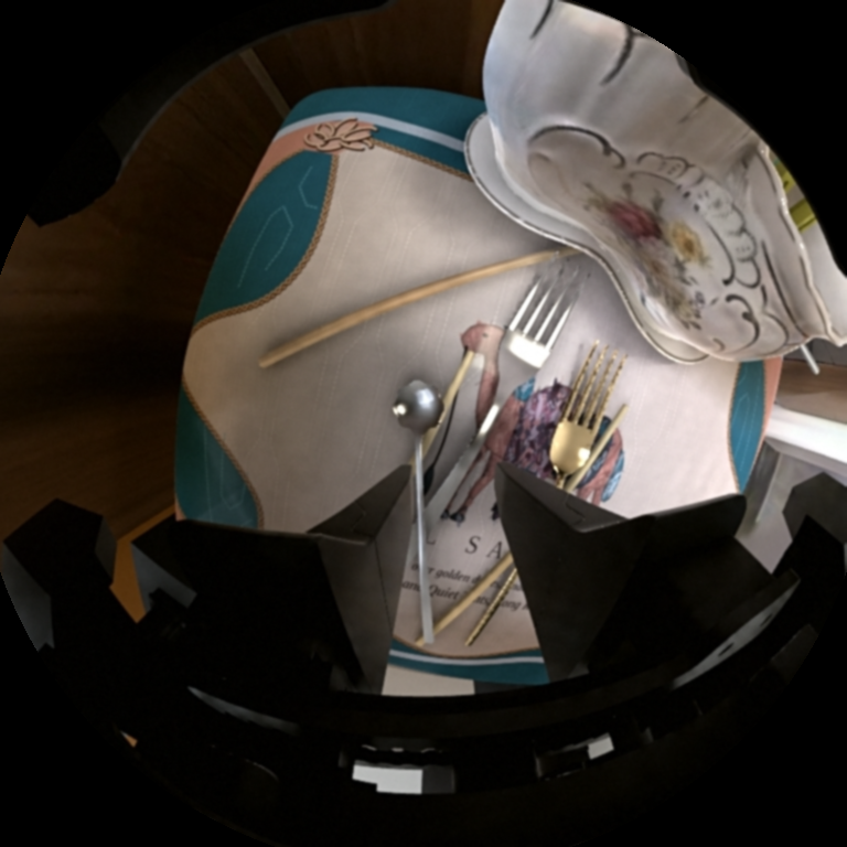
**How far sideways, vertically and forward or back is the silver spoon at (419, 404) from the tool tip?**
1 cm left, 1 cm up, 6 cm forward

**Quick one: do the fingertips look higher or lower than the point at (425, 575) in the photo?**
Higher

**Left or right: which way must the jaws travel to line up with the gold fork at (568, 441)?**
Right

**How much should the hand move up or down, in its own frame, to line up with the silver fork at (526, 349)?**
4 cm up

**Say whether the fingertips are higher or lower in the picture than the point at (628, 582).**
Higher

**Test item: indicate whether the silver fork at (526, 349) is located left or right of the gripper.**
Right

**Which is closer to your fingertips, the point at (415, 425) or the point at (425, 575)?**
The point at (415, 425)

